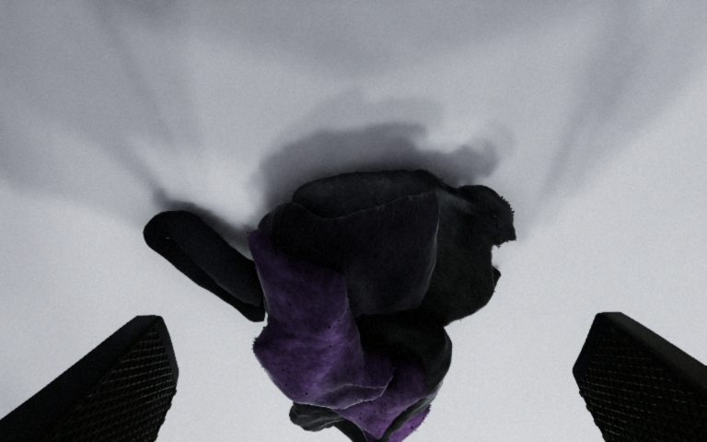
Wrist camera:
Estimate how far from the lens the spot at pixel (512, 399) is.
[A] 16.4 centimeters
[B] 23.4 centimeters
A
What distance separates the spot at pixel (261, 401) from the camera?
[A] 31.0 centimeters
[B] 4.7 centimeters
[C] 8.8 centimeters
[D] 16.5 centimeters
D
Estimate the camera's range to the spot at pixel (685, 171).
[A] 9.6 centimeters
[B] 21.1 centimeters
A
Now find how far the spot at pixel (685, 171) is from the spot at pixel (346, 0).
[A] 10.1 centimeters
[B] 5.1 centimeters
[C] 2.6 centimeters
A
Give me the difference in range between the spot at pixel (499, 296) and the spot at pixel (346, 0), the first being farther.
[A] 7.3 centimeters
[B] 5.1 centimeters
B
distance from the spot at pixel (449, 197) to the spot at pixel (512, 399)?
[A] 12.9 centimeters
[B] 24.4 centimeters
A
